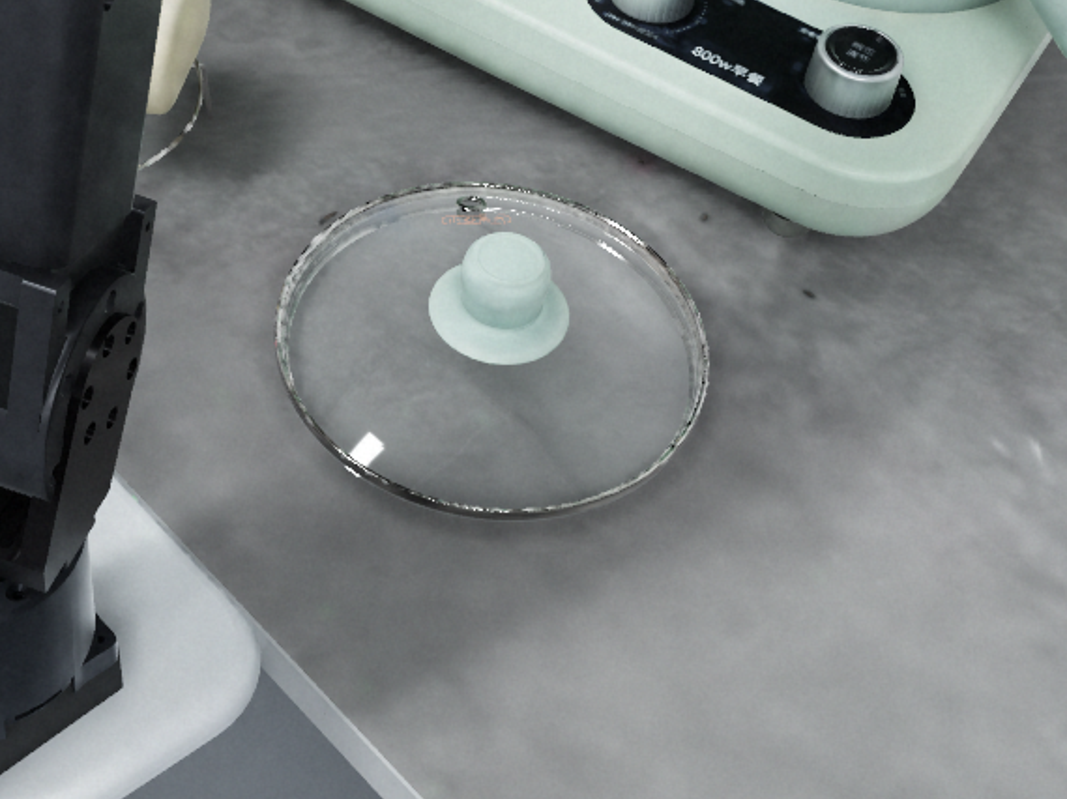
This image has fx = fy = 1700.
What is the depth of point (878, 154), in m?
0.617
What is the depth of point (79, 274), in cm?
40.4
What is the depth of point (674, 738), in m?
0.531
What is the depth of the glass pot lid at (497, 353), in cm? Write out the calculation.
Real size ≈ 15.5 cm
Edge pixels: (279, 299), (703, 405)
Size in the image = √((703 - 279)² + (405 - 299)²) = 437 px
Depth = focal length × real size / size in the image = 1700 × 15.5 / 437 = 60.3 cm
